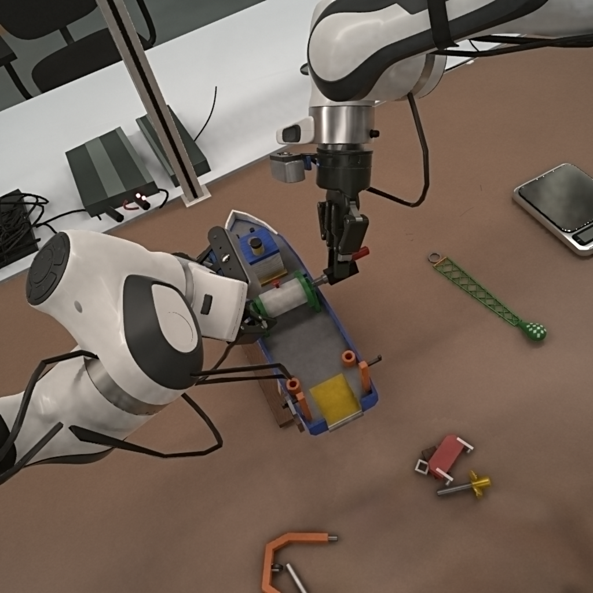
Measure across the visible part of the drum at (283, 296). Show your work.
Actual size ≈ 7.6 cm
Edges: (258, 308), (308, 286)
Size in the image = sqrt((308 - 258)^2 + (308 - 286)^2) = 55 px
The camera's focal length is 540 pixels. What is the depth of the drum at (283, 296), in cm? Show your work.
Distance = focal length * actual size / size in the image = 540 * 7.6 / 55 = 74.6 cm
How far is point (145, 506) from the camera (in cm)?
87.2
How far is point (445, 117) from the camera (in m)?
1.296
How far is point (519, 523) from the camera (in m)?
0.768
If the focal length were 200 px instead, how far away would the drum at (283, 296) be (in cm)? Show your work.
Distance = focal length * actual size / size in the image = 200 * 7.6 / 55 = 27.6 cm
